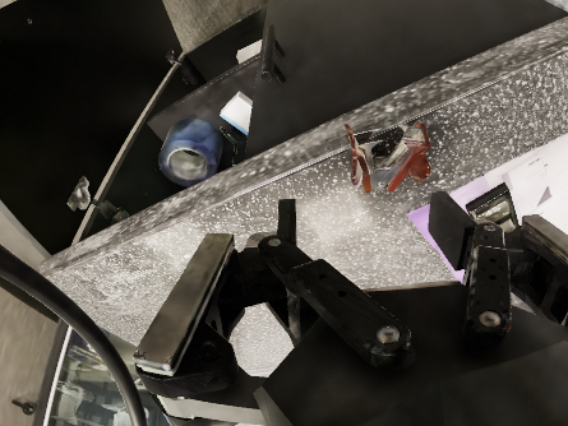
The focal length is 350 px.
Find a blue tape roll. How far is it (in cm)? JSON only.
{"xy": [189, 138], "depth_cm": 58.5}
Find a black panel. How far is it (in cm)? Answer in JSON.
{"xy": [45, 157], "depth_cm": 38.0}
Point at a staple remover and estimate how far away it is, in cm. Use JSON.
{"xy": [389, 174], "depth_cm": 20.2}
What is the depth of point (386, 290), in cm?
9.4
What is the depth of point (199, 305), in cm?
8.1
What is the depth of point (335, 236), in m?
0.266
